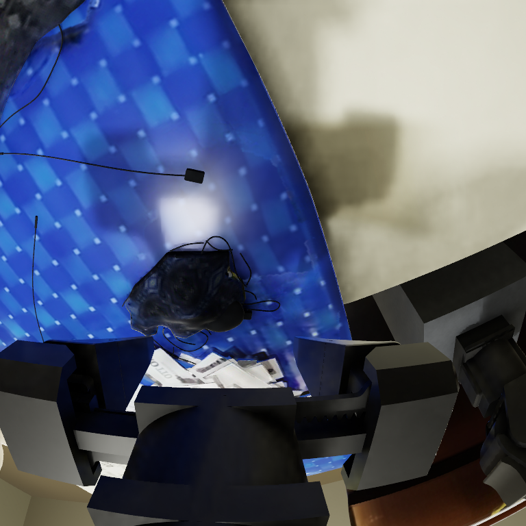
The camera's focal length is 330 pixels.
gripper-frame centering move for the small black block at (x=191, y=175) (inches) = 1 to the left, 4 up
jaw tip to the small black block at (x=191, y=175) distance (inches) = 4
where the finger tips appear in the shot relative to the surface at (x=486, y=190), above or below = below
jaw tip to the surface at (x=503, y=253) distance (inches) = 12
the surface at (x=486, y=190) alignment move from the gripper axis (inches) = 9 to the right, 4 up
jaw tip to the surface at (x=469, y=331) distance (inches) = 10
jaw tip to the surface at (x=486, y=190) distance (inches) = 10
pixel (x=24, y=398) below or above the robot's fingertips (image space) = below
